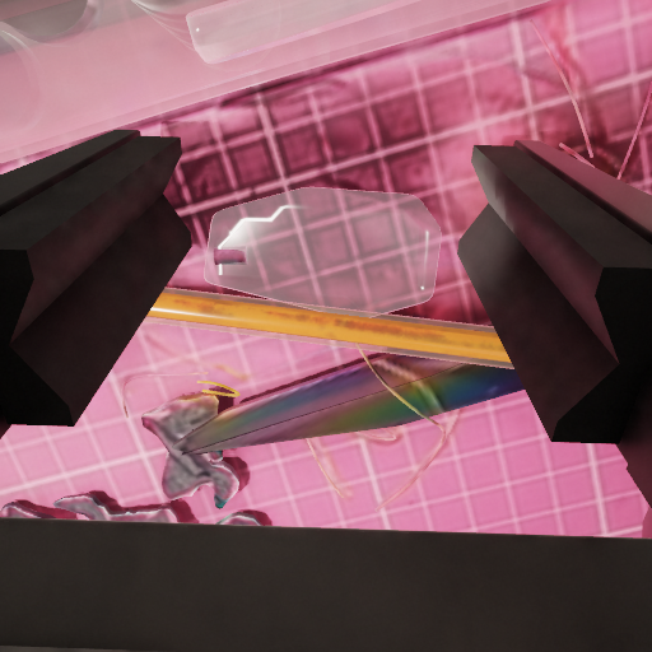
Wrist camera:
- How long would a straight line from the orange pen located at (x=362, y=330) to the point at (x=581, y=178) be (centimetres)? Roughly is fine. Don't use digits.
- Five centimetres
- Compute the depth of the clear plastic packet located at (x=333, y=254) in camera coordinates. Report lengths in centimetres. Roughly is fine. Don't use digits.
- Eleven centimetres
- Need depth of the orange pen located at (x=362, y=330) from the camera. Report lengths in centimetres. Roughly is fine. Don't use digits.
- Ten centimetres
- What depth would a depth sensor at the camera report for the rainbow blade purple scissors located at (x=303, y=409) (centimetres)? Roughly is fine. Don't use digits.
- Eleven centimetres
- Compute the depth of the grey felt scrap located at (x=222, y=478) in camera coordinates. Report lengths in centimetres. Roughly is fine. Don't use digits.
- Twelve centimetres
